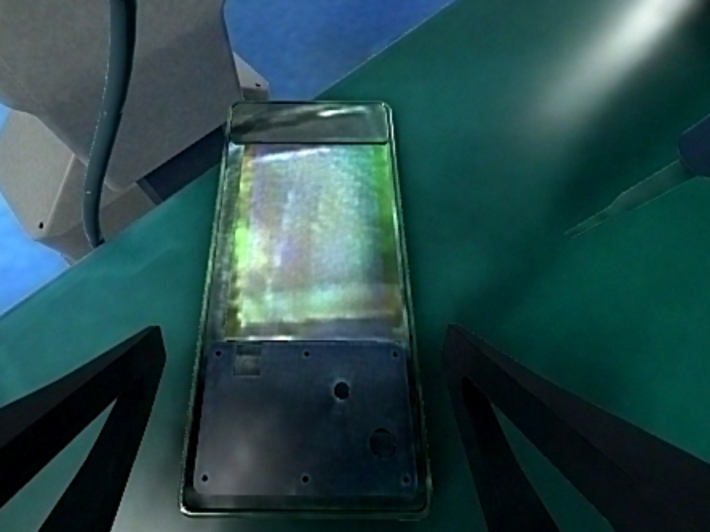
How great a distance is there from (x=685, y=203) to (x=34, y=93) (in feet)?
1.213

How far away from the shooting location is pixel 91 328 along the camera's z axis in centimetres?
13.1

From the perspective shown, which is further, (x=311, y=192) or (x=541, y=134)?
(x=541, y=134)

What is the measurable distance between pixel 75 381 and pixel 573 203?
0.640 feet

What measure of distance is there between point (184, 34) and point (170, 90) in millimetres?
49

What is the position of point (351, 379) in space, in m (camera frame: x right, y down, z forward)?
(-0.004, 0.038, 0.130)

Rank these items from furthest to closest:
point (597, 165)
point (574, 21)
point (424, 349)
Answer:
point (574, 21) > point (597, 165) > point (424, 349)

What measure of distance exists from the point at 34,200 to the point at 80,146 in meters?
0.360

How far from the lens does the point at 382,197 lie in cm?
15.3

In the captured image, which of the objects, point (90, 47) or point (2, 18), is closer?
point (2, 18)

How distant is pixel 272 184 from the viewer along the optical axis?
149 mm

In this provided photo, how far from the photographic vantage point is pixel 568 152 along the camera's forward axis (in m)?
0.184

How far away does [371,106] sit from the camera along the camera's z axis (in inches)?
6.62

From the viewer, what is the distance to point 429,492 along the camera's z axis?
125 mm

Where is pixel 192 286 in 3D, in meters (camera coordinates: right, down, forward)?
(-0.069, 0.008, 0.140)

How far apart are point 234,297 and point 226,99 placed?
279mm

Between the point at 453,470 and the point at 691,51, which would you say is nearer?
the point at 453,470

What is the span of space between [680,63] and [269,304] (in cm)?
26.2

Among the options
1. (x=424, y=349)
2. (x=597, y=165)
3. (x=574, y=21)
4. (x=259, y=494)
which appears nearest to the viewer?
(x=259, y=494)

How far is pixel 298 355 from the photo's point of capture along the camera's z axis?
0.130 metres

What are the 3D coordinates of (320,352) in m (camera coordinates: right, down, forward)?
(-0.015, 0.029, 0.132)

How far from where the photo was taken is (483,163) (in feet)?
0.577

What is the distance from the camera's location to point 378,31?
118.7cm
